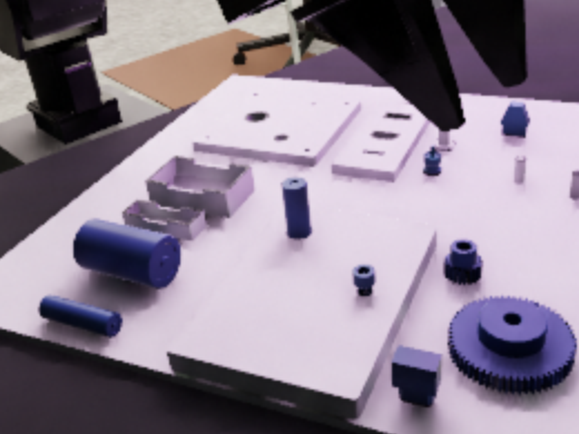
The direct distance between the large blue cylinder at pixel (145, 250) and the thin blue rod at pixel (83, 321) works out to 0.053 metres.
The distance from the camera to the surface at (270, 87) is 0.681 metres.
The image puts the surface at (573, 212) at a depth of 0.454 metres.
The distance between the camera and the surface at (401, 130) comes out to 0.559 metres.
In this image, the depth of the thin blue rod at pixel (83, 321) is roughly 0.394 metres.
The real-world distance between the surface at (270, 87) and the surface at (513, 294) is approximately 0.365 metres.
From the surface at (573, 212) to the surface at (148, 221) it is 0.283 metres.
